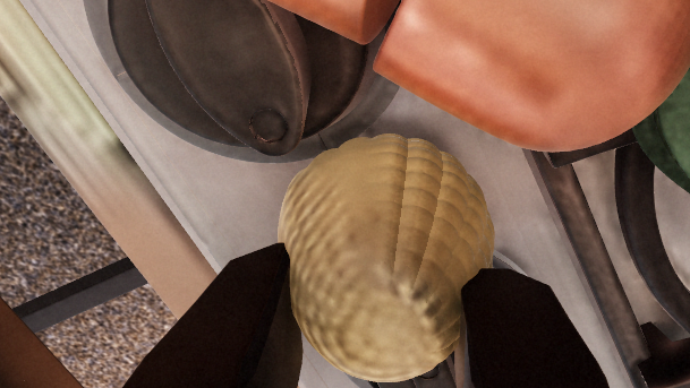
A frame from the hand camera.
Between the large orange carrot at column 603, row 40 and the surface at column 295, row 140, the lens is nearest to the large orange carrot at column 603, row 40.
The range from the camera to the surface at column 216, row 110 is 122 millimetres.
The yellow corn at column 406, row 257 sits 103 millimetres from the camera.
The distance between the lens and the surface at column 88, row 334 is 907 millimetres.
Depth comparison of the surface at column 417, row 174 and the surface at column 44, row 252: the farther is the surface at column 44, row 252.
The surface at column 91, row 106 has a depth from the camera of 162 millimetres.
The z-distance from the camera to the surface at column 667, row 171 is 105 millimetres.
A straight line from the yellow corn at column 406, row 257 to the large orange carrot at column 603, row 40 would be 41 millimetres long.
